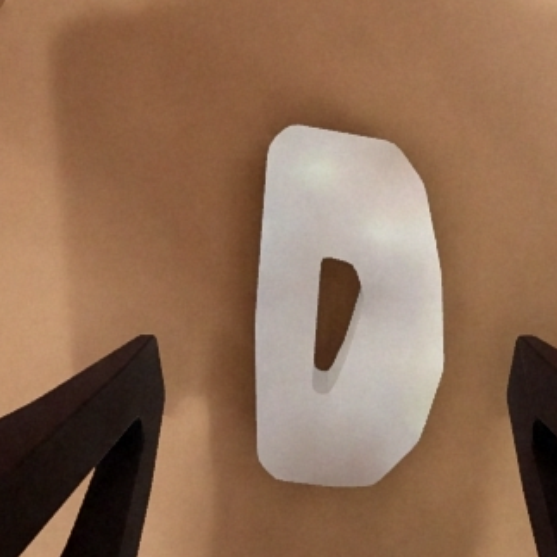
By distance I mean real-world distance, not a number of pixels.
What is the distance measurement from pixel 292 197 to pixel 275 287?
0.055 feet

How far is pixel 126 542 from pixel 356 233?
0.207ft

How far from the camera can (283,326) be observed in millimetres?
128

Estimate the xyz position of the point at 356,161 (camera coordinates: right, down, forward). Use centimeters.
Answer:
(1.4, -2.1, 12.1)

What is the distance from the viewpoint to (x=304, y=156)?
0.12 metres

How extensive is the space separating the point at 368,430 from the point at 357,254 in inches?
1.36

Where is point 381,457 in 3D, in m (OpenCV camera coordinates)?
(0.020, 0.035, 0.132)

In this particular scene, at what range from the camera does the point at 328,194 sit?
12.2 cm

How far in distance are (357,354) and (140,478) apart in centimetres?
4.5

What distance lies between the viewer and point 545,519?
0.10m

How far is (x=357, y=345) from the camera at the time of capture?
0.418 ft

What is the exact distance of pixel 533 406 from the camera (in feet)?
0.34

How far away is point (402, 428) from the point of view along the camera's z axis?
5.12 inches

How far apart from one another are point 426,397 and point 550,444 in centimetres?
2.8

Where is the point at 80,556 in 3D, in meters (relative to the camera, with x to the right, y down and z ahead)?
(-0.028, 0.039, 0.099)

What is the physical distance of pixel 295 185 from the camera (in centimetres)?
12.2

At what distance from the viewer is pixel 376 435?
13.1 cm

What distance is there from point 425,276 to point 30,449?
76 millimetres
